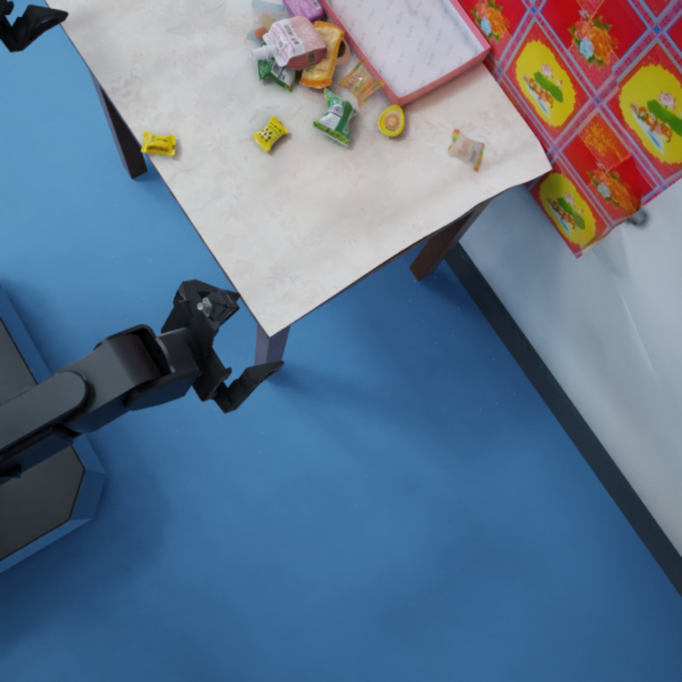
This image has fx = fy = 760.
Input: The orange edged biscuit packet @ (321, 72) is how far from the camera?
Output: 110.1 centimetres
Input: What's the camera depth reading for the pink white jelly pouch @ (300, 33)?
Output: 109.6 centimetres
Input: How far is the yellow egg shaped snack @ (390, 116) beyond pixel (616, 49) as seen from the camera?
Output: 19.6 centimetres
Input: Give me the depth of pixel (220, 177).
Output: 108.0 centimetres
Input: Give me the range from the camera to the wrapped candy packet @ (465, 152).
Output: 111.4 centimetres
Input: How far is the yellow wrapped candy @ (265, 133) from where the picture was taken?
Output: 108.4 centimetres
